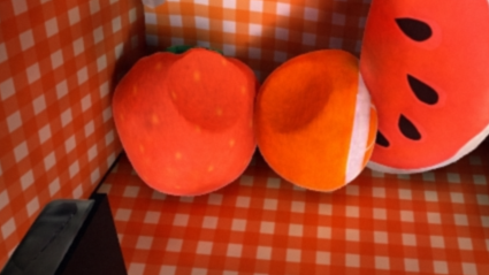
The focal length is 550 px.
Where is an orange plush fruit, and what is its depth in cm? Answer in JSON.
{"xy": [302, 109], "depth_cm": 18.9}
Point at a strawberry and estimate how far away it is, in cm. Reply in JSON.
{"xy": [188, 138], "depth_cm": 18.4}
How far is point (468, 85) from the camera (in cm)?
16.6
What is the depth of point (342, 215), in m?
0.209
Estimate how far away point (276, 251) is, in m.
0.196
